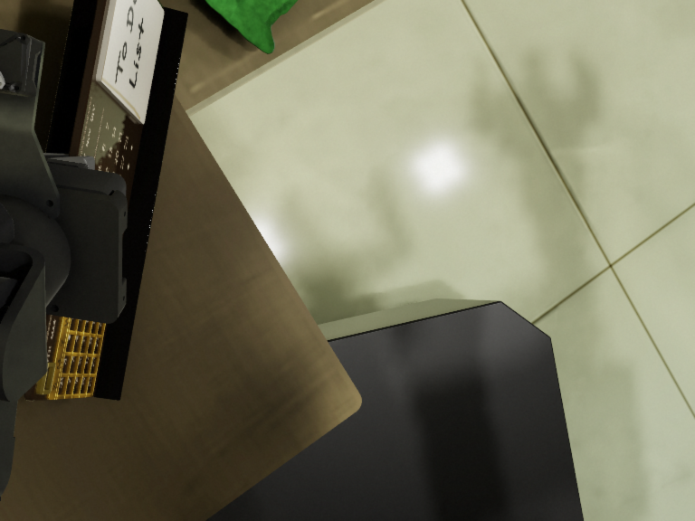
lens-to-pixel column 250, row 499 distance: 4.2 feet
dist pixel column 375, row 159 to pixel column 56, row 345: 3.5 feet
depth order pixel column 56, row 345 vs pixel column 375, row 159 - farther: pixel column 375, row 159
